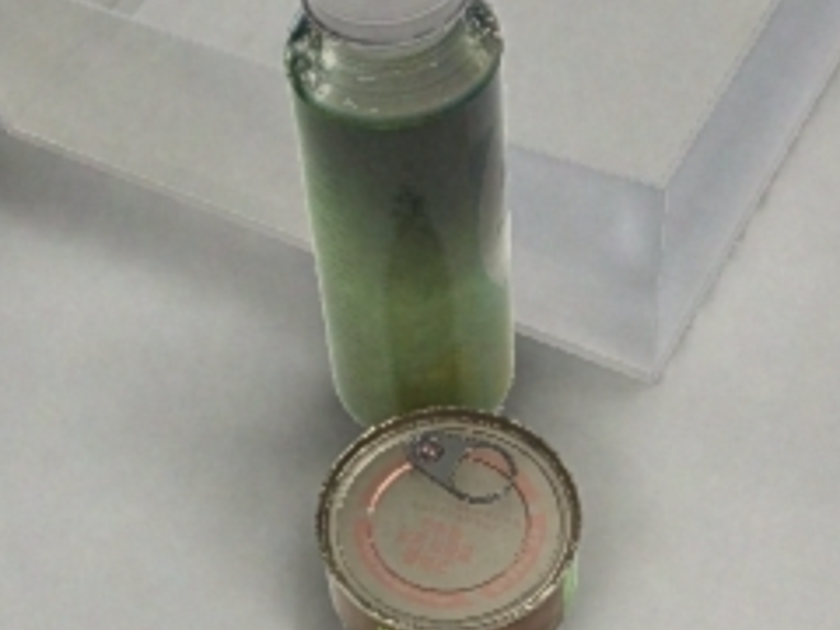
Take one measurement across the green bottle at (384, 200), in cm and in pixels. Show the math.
Physical size ≈ 5.4 cm
Edges: (308, 207), (507, 190)
Size in the image = √((507 − 308)² + (207 − 190)²) = 200 px
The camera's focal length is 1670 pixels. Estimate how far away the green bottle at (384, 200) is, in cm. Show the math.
Distance = focal length × physical size ÷ size in the image = 1670 × 5.4 ÷ 200 = 45.1 cm
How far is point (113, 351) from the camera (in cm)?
56.4
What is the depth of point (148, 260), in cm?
58.5
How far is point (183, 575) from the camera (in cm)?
51.2
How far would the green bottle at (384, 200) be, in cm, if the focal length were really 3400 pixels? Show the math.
Distance = focal length × physical size ÷ size in the image = 3400 × 5.4 ÷ 200 = 91.8 cm
